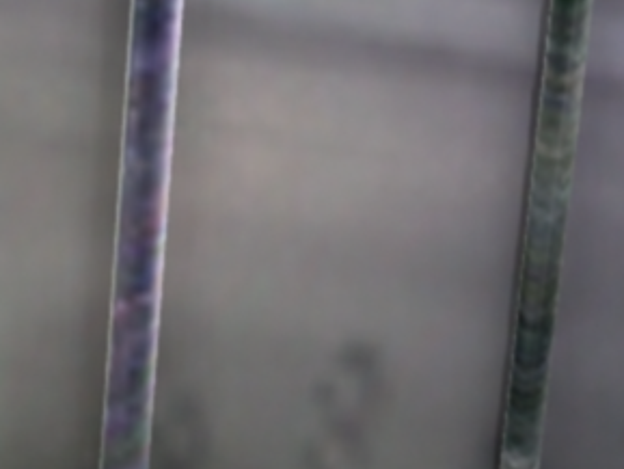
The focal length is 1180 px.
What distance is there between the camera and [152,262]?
0.112m

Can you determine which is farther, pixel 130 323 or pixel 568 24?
pixel 568 24

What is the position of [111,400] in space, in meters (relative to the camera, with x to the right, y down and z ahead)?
(-0.020, 0.016, 0.115)

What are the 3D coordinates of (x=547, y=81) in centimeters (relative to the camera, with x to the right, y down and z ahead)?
(2.8, -1.8, 14.2)

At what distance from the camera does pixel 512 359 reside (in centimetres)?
15.3

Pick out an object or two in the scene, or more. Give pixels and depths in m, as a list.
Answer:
- rod (115, 467): 0.117 m

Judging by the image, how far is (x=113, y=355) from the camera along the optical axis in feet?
0.375

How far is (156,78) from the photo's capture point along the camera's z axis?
4.22 inches

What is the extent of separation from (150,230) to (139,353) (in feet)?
0.040

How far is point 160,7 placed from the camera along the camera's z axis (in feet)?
0.346

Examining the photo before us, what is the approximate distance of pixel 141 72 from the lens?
0.351 ft

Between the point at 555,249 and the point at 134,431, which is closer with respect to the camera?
the point at 134,431

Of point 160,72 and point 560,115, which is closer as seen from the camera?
point 160,72

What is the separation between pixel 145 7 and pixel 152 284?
26mm

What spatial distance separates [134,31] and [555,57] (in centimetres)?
5.6

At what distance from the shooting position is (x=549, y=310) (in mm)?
149

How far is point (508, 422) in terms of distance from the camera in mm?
154
